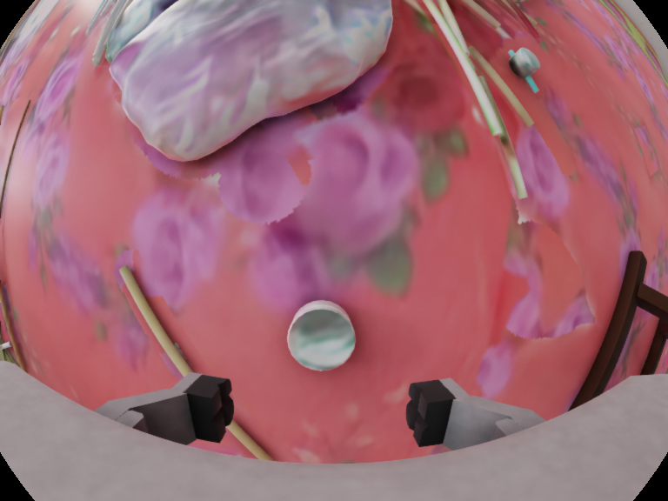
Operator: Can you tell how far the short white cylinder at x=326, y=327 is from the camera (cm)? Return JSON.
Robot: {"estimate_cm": 15.2}
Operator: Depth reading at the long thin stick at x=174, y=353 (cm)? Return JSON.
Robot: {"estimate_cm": 16.7}
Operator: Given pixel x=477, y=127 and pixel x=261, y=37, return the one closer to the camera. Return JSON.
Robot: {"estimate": "pixel x=261, y=37"}
